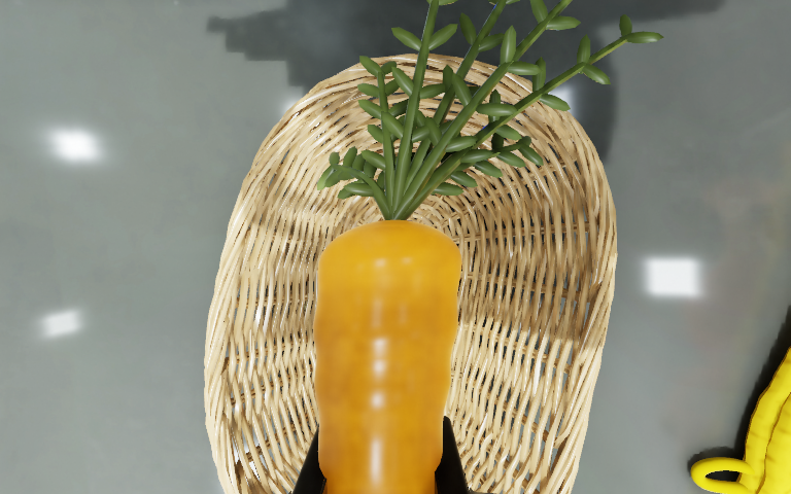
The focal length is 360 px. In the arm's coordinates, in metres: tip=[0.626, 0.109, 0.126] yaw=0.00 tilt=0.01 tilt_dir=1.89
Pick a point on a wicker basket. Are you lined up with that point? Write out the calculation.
Wicker basket: pixel (568, 456)
Spot straight below the gripper: (390, 342)
Offset right in the image ≈ 0.072 m
Offset up in the image ≈ -0.026 m
Image right, in the arm's axes = (cos(yaw), sin(yaw)) = (cos(0.00), sin(0.00)) = (1.000, 0.000)
Image up, in the arm's axes = (-sin(yaw), cos(yaw)) = (0.000, 1.000)
Move = offset right × image right + offset up × image up = 0.072 × (1.000, 0.000) + (-0.026) × (0.000, 1.000) = (0.072, -0.026) m
Target = tip + move = (0.626, 0.109) + (0.072, -0.026) = (0.698, 0.083) m
Length of the move = √(0.072² + (-0.026)²) = 0.077 m
Lined up (within 0.02 m)? 0.077 ≥ 0.02, so no
